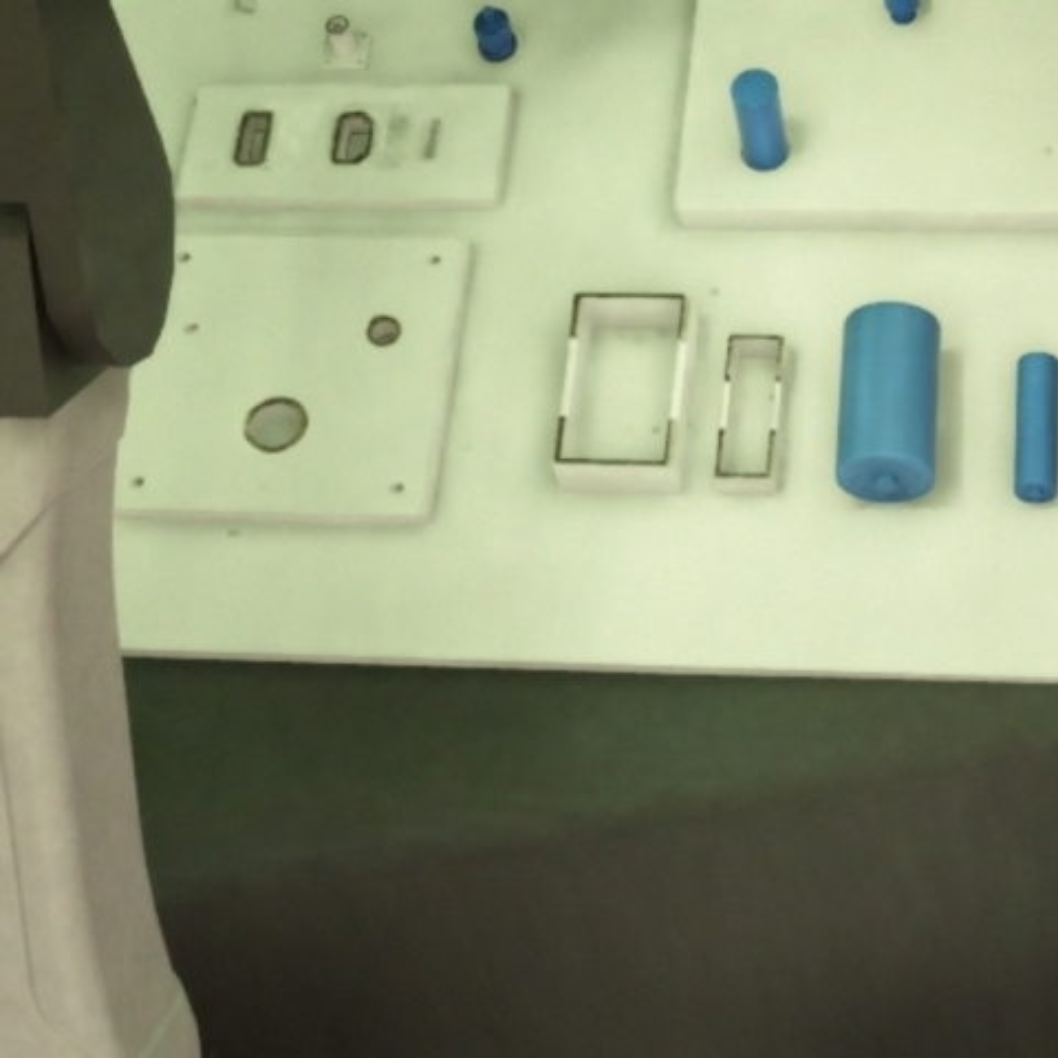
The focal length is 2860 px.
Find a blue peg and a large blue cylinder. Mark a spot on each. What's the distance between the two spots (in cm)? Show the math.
Blue peg: pixel (752, 100), depth ≈ 95.5 cm
Large blue cylinder: pixel (880, 470), depth ≈ 91.5 cm
Difference in the image plane ≈ 13.1 cm
Depth difference = 95.5 − 91.5 = 4.0 cm
Straight-line distance = √(difference in the image plane² + depth difference²) = √(13.1² + 4.0²) = 13.7 cm
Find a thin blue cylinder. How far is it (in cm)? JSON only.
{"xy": [1041, 448], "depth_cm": 92.0}
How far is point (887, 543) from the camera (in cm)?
92.7
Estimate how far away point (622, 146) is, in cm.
101.4
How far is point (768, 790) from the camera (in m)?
0.895
